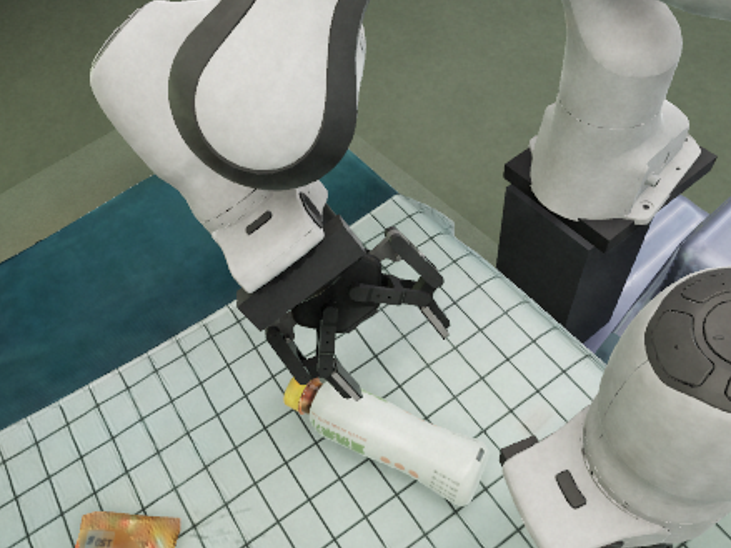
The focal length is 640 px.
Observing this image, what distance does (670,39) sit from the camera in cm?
62.7

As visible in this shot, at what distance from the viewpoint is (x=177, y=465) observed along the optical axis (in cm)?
68.7

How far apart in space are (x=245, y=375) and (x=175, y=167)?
370mm

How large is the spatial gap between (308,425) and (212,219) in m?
0.328

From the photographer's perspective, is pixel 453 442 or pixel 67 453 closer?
pixel 453 442

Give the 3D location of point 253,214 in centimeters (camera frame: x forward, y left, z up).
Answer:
(43.5, 7.6, 4.1)

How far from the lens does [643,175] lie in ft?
2.409

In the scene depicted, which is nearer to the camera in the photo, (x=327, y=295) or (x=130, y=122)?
(x=130, y=122)

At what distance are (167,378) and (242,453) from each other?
0.441ft

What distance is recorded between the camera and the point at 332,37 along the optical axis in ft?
0.991

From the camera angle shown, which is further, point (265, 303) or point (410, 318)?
point (410, 318)

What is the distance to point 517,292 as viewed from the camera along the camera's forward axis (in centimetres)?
76.9

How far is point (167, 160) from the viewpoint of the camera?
0.419 metres

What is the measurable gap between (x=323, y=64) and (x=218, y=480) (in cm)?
50.3

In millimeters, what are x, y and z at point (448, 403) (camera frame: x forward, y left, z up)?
(700, -89, -138)

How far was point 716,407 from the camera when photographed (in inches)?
10.40

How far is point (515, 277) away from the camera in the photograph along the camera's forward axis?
988 mm
